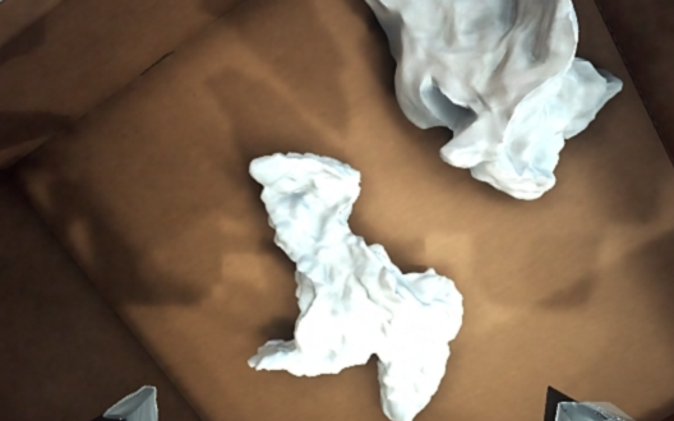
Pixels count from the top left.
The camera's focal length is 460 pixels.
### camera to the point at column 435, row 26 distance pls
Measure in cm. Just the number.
11.9

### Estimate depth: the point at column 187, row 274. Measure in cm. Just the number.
15.5

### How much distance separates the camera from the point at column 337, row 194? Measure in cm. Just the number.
13.9

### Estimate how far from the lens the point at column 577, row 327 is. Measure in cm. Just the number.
15.5

